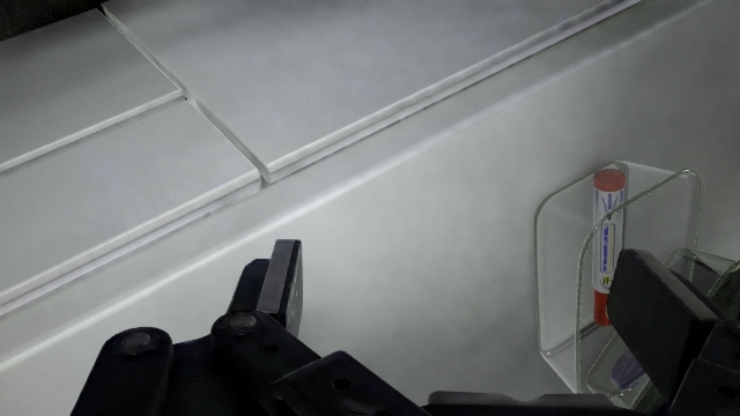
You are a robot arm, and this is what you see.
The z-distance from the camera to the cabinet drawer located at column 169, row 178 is 35.7 cm.
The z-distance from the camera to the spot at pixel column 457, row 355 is 40.3 cm.
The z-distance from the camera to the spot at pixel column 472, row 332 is 40.1 cm.
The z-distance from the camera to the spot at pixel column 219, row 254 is 27.8 cm.
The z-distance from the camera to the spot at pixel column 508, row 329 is 42.1 cm.
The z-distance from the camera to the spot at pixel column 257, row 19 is 61.0 cm.
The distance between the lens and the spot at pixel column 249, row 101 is 43.0 cm.
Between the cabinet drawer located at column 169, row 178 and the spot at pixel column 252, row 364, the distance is 28.1 cm.
